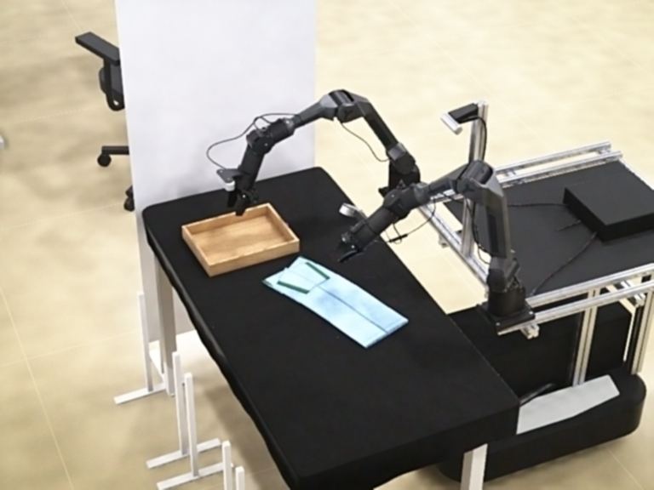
The estimated depth of the spot at (282,22) from the camera is 363 cm.
The segment joining the box near (237,249) and the spot at (318,117) has a length of 45 cm.
Along the camera's viewing axis, the box near (237,249) is 357 cm out.
In camera coordinates, the spot at (428,285) has a depth of 463 cm.
